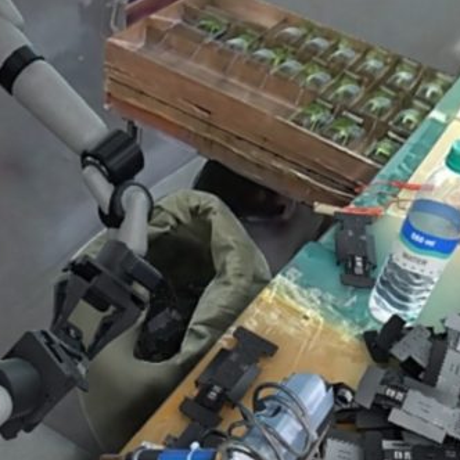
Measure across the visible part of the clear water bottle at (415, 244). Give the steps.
True span ≈ 5.8 cm
Edge pixels: (396, 235), (448, 259)
Apparent span = √((448 - 396)² + (259 - 235)²) = 57 px
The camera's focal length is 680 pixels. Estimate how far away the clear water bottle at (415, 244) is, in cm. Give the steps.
Distance from the camera = focal length × true span / apparent span = 680 × 5.8 / 57 = 69.2 cm
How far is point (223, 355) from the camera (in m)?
0.70
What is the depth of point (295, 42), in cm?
152.5
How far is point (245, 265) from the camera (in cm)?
124.1
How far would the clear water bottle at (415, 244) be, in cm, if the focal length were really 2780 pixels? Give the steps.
Distance from the camera = focal length × true span / apparent span = 2780 × 5.8 / 57 = 282.9 cm
